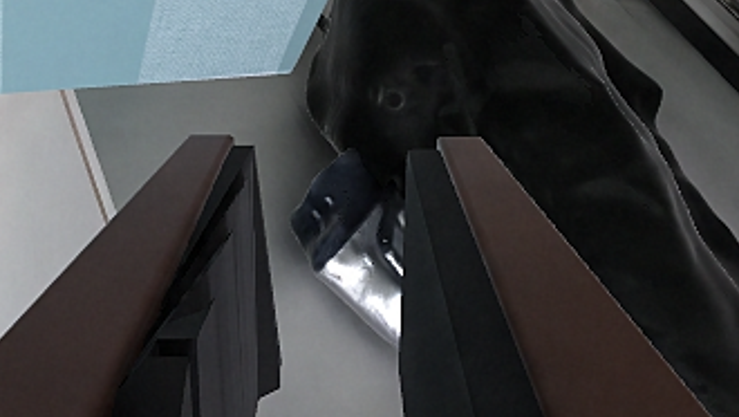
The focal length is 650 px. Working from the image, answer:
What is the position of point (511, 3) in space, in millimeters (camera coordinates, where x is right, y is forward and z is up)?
(97, 428, 142)

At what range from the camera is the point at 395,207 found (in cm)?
39.7

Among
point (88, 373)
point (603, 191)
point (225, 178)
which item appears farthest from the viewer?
point (603, 191)

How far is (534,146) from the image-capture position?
39.2 cm

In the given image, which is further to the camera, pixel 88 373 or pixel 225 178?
pixel 225 178

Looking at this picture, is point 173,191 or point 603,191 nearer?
point 173,191

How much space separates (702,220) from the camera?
0.529 metres

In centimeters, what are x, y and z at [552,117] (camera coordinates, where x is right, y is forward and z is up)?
(11.2, 39.4, 5.8)

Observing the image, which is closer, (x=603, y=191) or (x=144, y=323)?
(x=144, y=323)

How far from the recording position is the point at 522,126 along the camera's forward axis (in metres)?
0.399

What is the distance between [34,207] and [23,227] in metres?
0.048

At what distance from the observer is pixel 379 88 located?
406 millimetres

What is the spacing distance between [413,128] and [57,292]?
1.285 feet

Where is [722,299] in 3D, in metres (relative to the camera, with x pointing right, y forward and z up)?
(0.202, 0.379, -0.048)

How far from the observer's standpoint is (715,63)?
2.696ft

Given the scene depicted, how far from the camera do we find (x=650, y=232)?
36.5 cm

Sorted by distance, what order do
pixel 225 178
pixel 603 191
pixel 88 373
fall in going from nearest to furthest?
1. pixel 88 373
2. pixel 225 178
3. pixel 603 191

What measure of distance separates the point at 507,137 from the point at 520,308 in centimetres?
37.7

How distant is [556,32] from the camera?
42.3cm

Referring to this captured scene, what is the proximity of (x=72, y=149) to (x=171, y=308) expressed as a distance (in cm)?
52.7

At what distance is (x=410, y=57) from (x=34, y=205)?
1.337 feet

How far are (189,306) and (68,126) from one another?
0.536 meters

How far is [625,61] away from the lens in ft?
2.019
